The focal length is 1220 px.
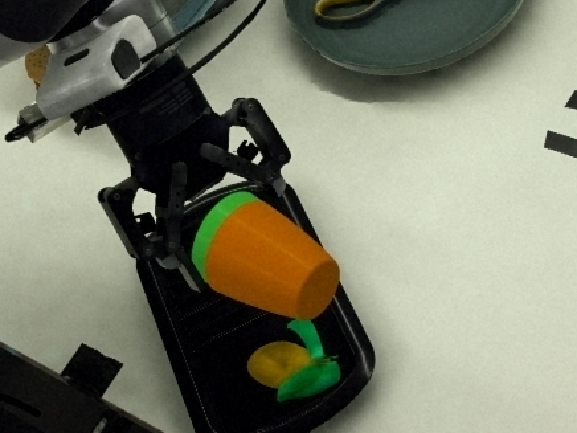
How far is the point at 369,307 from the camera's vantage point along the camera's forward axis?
1015 mm

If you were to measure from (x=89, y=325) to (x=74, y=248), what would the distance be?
8.8 cm

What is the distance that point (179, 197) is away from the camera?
90.9cm

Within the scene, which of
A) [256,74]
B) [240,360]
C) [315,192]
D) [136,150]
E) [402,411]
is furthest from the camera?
[256,74]

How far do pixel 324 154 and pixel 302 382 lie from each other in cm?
24.0

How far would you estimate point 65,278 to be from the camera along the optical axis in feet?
3.694

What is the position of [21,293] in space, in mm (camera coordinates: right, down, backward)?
(-244, 70, -1132)

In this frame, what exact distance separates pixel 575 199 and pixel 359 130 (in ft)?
0.704

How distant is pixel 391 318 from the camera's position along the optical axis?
39.52 inches

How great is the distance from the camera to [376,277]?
103.0cm

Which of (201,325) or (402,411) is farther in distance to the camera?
(201,325)

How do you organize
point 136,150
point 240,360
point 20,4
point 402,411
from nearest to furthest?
point 20,4 → point 136,150 → point 402,411 → point 240,360

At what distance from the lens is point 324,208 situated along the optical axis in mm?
1084

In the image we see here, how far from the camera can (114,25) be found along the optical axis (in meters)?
0.849

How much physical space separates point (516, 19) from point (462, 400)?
0.390m

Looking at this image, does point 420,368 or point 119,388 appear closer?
point 420,368

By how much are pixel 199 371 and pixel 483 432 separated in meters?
0.244

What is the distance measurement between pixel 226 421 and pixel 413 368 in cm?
15.7

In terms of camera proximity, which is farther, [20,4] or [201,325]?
[201,325]

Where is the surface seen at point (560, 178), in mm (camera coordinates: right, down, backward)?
(231, -32, -1030)

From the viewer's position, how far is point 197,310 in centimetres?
105.9

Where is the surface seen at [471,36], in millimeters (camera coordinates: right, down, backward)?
(172, -169, -1139)

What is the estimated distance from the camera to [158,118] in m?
0.878
